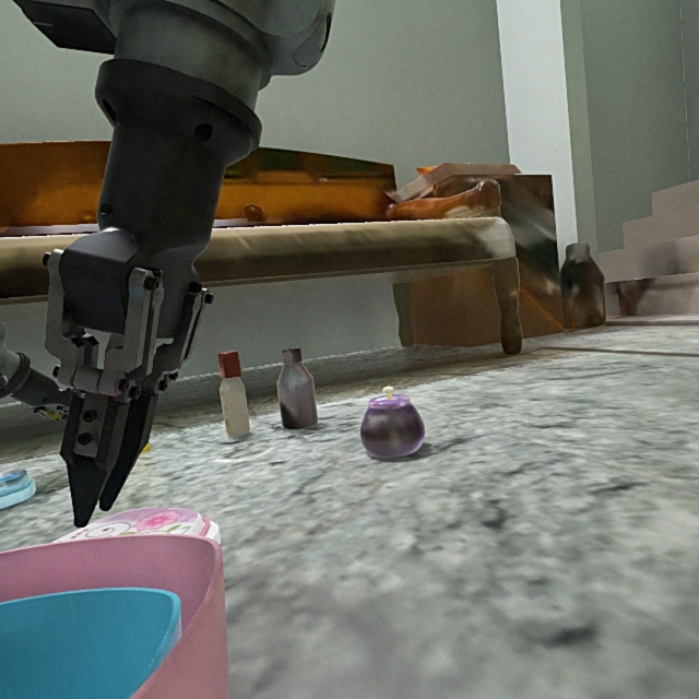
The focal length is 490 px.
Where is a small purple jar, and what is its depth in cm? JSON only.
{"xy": [379, 438], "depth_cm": 65.2}
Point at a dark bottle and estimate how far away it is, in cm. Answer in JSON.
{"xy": [292, 410], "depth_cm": 87.0}
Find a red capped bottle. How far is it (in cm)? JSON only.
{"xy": [237, 426], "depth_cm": 87.6}
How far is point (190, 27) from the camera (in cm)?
19.9
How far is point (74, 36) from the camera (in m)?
0.234
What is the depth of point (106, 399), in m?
0.210
